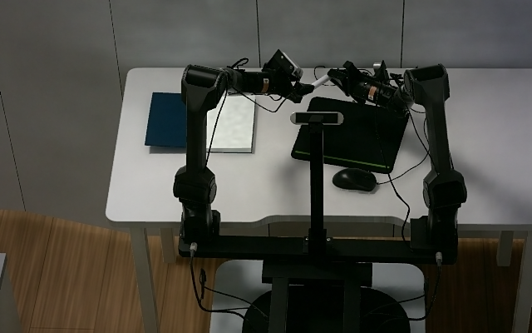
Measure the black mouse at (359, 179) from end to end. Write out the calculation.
Real size ≈ 11.3 cm
Endpoints: (333, 176), (376, 181)
Apparent size = √((376 − 333)² + (181 − 176)²) = 43 px
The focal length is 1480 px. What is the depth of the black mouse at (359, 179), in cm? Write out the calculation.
Distance from the camera = focal length × real size / apparent size = 1480 × 11.3 / 43 = 388.9 cm
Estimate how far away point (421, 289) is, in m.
3.783
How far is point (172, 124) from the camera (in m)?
4.044
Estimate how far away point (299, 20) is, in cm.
411.0
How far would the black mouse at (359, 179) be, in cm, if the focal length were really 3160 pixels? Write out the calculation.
Distance from the camera = focal length × real size / apparent size = 3160 × 11.3 / 43 = 830.4 cm
